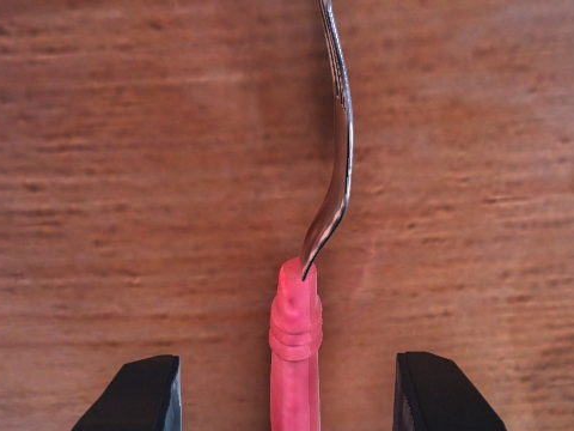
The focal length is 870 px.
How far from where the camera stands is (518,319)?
0.670ft

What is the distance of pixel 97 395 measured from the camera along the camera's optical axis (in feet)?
0.693

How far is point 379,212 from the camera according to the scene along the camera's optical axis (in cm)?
19.3

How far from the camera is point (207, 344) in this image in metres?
0.206

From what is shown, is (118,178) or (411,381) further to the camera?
(118,178)

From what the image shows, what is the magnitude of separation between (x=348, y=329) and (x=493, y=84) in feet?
0.215

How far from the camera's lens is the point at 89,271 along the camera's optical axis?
19.8cm

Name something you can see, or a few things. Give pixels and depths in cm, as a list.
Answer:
- fork (289, 374): 18.3 cm

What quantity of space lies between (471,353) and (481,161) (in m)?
0.049

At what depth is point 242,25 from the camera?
0.177 metres

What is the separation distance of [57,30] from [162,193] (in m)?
0.041

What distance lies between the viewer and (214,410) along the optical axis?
0.213 meters

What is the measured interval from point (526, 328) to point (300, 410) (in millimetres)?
59

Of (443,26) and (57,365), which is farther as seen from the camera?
(57,365)

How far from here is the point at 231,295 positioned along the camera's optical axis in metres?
0.201

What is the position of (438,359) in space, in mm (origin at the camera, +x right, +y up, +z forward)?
(31, -30, 178)

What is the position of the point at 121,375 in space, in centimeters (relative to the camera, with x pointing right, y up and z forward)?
(-3.3, -3.2, 17.4)

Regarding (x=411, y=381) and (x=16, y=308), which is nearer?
(x=411, y=381)
